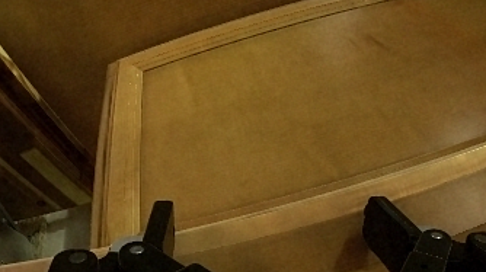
left/right distance from the fingertips to pixel column 377, row 128
Answer in mm. -> 192 right
Pixel column 128, row 154 sits on which side of the fingers, left or right? -> left
What is the forward (approach-axis) distance from the jaw tips to pixel column 128, row 154 in mm? Just the number. -> 369
